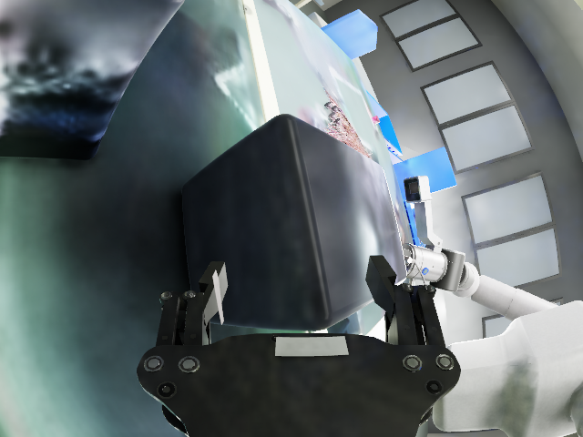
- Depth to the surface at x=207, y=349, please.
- Roughly 6.3 cm.
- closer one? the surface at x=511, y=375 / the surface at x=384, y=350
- The surface at x=384, y=350.
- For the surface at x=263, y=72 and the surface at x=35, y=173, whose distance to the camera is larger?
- The surface at x=263, y=72.
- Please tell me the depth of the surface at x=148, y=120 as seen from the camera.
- Roughly 24.4 cm.
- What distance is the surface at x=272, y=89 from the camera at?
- Roughly 45.3 cm.
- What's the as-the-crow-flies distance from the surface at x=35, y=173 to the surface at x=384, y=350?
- Roughly 27.0 cm.
